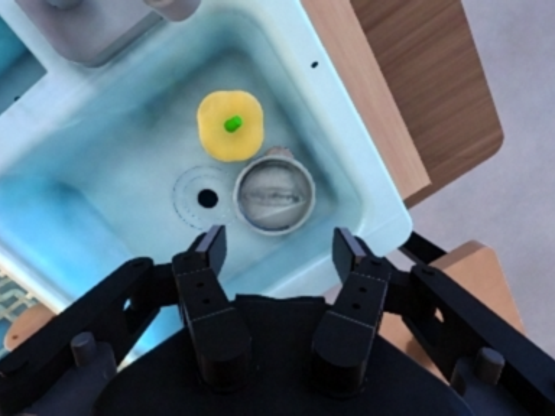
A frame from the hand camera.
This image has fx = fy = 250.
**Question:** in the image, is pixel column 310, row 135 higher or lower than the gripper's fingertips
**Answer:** Pixel column 310, row 135 is higher in the image.

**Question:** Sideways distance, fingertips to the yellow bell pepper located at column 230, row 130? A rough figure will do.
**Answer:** Around 3 cm to the left.

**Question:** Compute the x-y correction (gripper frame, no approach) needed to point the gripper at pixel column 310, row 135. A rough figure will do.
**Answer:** The alignment correction needed for pixel column 310, row 135 in the tool frame is 2 cm to the right and 6 cm up.

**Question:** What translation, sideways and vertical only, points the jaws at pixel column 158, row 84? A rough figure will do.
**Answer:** Go 8 cm to the left and 9 cm up.

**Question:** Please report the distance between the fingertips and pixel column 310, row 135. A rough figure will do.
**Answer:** About 8 cm from pixel column 310, row 135.

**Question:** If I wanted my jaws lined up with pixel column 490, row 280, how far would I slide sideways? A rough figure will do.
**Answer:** Just about 28 cm to the right.

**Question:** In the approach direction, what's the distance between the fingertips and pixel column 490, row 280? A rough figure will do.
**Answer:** Around 16 cm to go.

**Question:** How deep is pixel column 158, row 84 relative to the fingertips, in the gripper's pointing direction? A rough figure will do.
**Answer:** It's 5 cm.

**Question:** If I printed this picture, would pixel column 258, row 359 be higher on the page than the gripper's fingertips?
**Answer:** No.

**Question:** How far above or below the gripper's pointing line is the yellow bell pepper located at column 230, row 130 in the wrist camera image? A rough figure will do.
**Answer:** Looks like 6 cm up.

